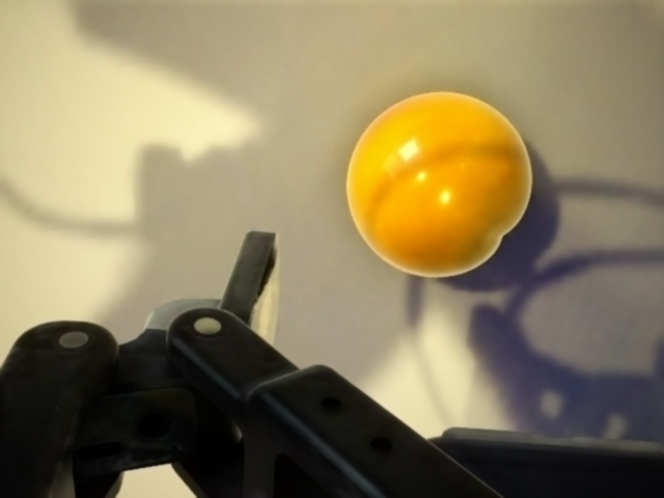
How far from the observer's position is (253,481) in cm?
9.8

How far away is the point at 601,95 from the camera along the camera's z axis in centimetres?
26.1

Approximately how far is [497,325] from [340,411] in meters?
0.220

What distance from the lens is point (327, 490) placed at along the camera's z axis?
0.084 meters

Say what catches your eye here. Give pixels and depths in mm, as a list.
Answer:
- round fruit [465,157]: 220 mm

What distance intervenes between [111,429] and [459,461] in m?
0.050

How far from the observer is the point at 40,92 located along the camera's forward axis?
0.877 ft

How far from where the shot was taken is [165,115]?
0.883 ft

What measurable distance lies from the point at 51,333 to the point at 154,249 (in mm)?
187

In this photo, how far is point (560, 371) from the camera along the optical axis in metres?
0.307

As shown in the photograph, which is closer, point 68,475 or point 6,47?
point 68,475

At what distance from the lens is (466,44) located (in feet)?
0.838

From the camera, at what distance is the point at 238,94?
10.44 inches

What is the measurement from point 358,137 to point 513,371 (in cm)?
11.8

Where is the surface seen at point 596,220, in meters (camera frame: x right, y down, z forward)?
(0.099, -0.011, 0.280)

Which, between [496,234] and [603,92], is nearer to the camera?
[496,234]

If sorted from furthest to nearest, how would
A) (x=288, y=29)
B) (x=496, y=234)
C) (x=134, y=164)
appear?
1. (x=134, y=164)
2. (x=288, y=29)
3. (x=496, y=234)

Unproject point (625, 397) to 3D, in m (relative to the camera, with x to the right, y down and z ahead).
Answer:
(0.122, 0.062, 0.311)
